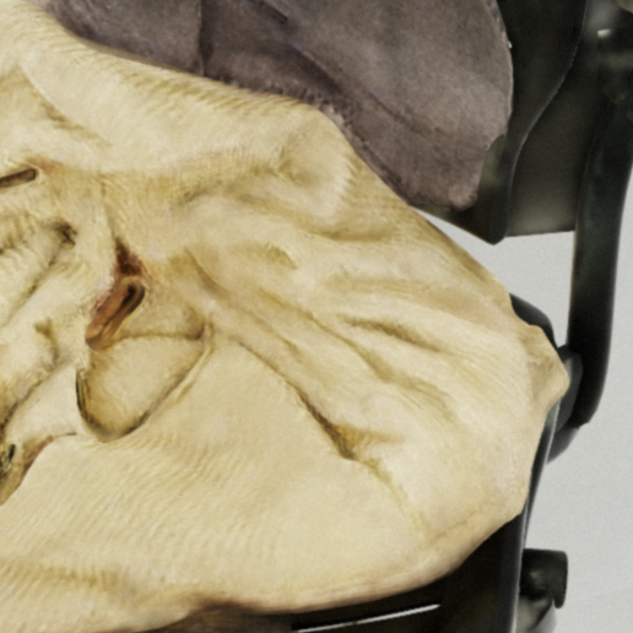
- Along the viewing direction, how far away is the surface at 290,573, in metres? Number only.
= 1.62
- How far from the camera would you say the yellow towel @ 124,298 is, in metres? Number only.
= 1.79
- What's the camera depth reading for the surface at 32,599, in metres? Number only.
= 1.62
- I'd like to know the distance between the yellow towel @ 124,298 and the surface at 32,599. Give it in metres. Number only.
= 0.23
- What depth would a depth sensor at the camera report for the surface at 600,270, in metres? Number only.
= 1.79
- Give me the depth of the surface at 187,454. Give it in metres. Number only.
= 1.68
- What's the spatial distance between the surface at 23,271 and the surface at 609,178, in metres? Number only.
= 0.29
